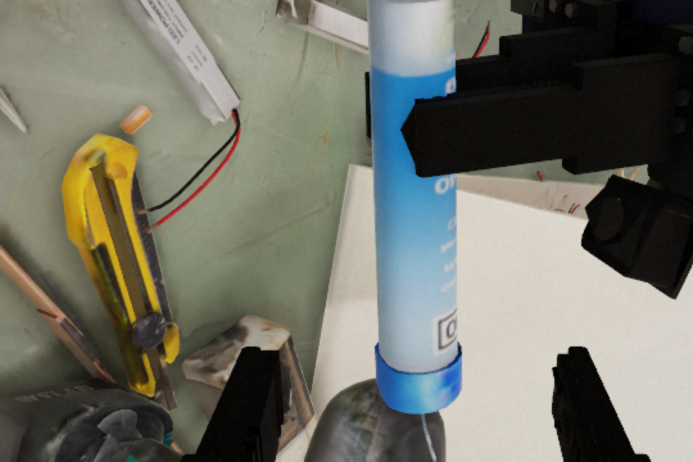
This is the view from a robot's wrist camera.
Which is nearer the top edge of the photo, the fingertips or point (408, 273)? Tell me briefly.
Point (408, 273) is nearer the top of the photo than the fingertips.
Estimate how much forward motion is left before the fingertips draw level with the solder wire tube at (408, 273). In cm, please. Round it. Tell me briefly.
Around 4 centimetres forward.
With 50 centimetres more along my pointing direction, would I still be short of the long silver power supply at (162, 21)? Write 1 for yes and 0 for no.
0
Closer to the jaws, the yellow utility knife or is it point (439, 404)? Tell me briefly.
It's point (439, 404) that's closer.
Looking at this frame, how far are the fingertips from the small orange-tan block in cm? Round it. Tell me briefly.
About 36 centimetres straight-line.
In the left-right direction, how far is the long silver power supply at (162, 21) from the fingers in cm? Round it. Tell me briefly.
13 centimetres left, approximately.
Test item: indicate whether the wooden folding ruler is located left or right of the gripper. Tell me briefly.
The wooden folding ruler? left.
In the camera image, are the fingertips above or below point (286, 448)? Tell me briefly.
The fingertips appear above point (286, 448) in the camera image.
